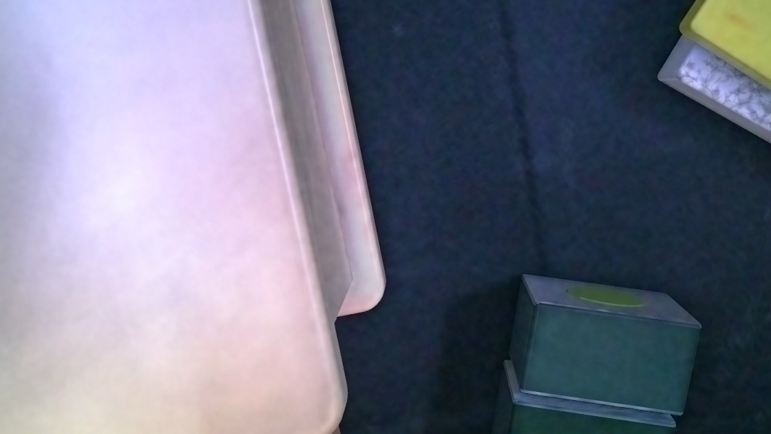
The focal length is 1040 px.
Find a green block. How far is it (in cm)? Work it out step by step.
Location: (652, 361)
Edges: (512, 331), (694, 357)
Size in the image = sqrt((694 - 512)^2 + (357 - 331)^2) = 184 px
Physical size: about 4.4 cm
Depth = focal length * physical size / size in the image = 1040 * 4.4 / 184 = 24.9 cm
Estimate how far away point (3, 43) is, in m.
0.152
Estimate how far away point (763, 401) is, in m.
0.263
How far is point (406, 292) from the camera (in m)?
0.266
